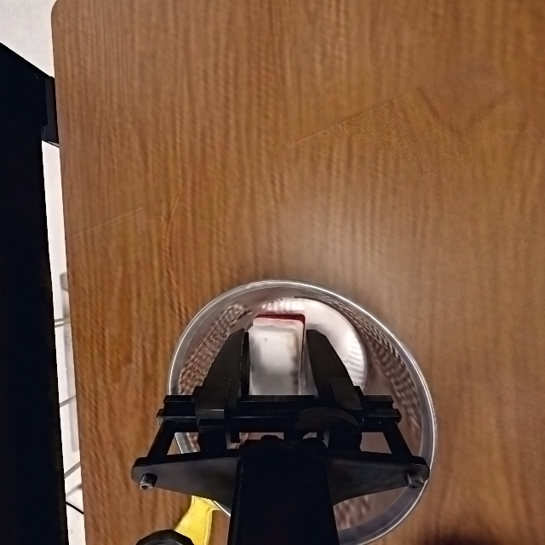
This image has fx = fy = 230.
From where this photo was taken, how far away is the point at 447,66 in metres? about 0.126 m
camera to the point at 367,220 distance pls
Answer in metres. about 0.137 m
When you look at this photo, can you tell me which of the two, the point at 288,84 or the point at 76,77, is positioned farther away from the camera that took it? the point at 76,77
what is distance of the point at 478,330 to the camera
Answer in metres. about 0.126 m
